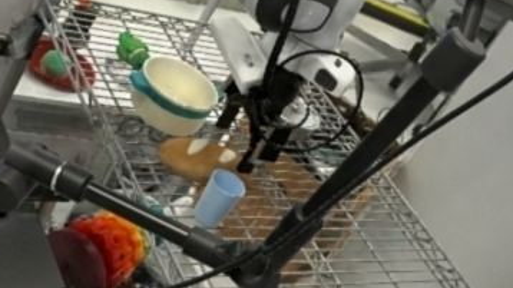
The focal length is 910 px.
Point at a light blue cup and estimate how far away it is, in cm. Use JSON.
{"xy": [215, 204], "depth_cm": 118.3}
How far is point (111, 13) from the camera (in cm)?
160.7
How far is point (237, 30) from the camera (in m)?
1.191
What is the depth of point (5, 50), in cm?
119.8
